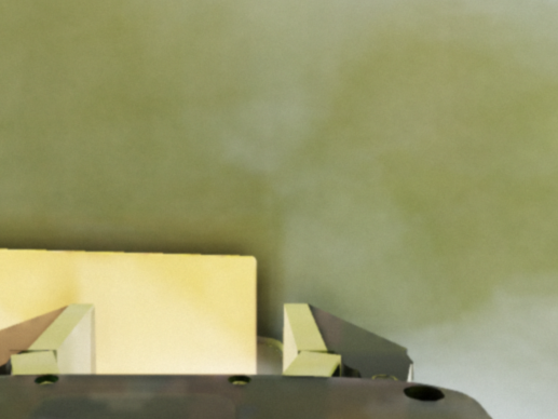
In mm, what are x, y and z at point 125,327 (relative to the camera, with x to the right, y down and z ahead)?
(-44, 34, 188)

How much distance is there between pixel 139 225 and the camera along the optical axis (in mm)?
196

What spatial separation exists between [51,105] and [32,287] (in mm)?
55

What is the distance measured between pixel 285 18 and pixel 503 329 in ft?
0.345

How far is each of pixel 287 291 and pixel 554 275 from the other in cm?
7.3

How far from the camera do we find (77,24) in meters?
0.191

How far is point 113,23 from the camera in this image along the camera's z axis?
7.46 inches

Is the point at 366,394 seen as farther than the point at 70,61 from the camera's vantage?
No

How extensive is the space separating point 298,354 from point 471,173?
8.1cm

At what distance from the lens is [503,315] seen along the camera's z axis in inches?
7.40

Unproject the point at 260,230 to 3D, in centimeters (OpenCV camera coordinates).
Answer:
(-0.5, 0.6, 19.2)

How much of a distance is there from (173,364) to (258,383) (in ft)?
0.366

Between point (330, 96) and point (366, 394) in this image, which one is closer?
point (366, 394)

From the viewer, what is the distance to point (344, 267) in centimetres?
19.1

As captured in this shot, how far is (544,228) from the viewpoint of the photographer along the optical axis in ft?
0.604

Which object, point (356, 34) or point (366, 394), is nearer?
point (366, 394)

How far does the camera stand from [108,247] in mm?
198

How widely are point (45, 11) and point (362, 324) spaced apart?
130 millimetres

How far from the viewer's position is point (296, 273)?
0.632ft

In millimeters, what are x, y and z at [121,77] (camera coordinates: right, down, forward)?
(-46, -39, 191)

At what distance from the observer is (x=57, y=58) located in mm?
193
